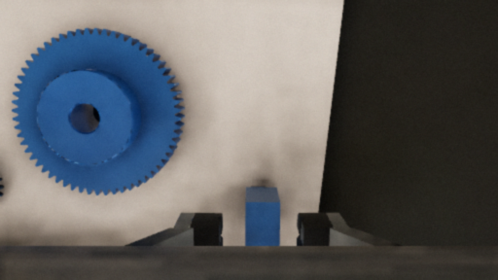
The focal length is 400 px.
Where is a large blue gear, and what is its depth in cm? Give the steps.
Pixel: (131, 124)
Opposite edges: (11, 111), (180, 111)
Apparent size = 180 − 11 = 169 px
Physical size ≈ 6.2 cm
Depth = focal length × physical size / apparent size = 400 × 6.2 / 169 = 14.7 cm
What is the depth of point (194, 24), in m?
0.150
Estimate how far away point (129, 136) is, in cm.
13.7
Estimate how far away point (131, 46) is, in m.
0.142
